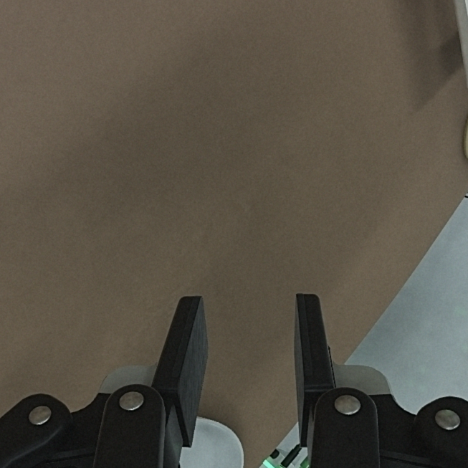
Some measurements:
In this image, is the spot at pixel <246, 183> less than 0.3 m from the tips of the fingers?
1. Yes
2. No
Answer: 1
Compute the lateral displacement of the spot at pixel <268, 26> from the center of the fingertips.
Answer: right 0.004 m
Must the end effector translate rightward to align with the spot at pixel <423, 72>?
1. Yes
2. No
Answer: 1
Which way, up or down in its own camera frame, should the end effector shift to point directly at the spot at pixel <268, 26>?
1. down
2. up
Answer: 2
